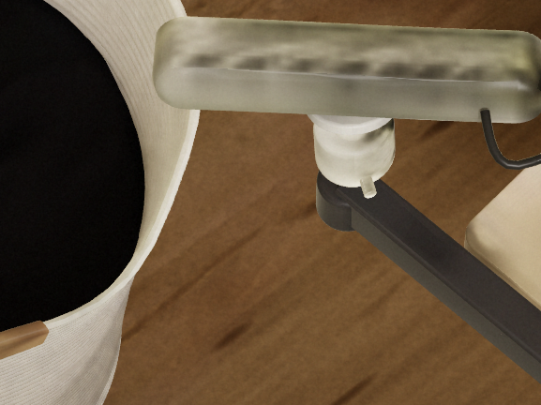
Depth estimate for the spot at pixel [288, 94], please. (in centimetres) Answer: 137 cm
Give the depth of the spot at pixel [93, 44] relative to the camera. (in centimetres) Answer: 211 cm
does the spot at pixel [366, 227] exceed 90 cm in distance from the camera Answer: yep
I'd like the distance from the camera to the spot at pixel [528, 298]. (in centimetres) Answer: 186 cm
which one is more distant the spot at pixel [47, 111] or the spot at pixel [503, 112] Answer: the spot at pixel [47, 111]
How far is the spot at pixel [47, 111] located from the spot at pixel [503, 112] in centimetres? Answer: 78 cm
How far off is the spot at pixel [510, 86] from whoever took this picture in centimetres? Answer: 136 cm
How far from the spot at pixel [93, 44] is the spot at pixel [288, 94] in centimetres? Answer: 75 cm
